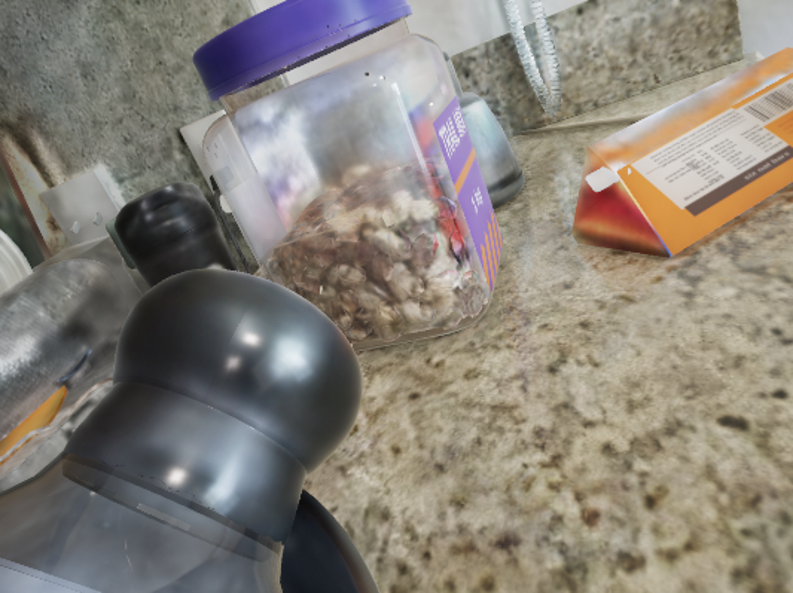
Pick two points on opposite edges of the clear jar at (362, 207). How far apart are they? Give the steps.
Actual span ~ 14.5 cm
Edges: (304, 58), (415, 340)
Span in pixels = sqrt((415 - 304)**2 + (340 - 58)**2) = 303 px
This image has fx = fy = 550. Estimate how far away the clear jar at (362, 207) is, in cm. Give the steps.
Distance from the camera = focal length * actual span / span in pixels = 550 * 14.5 / 303 = 26.3 cm
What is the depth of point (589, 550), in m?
0.157
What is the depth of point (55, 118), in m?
0.747
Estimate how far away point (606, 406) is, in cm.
20.4
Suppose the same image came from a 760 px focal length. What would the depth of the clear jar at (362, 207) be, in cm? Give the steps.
Distance from the camera = focal length * actual span / span in pixels = 760 * 14.5 / 303 = 36.4 cm
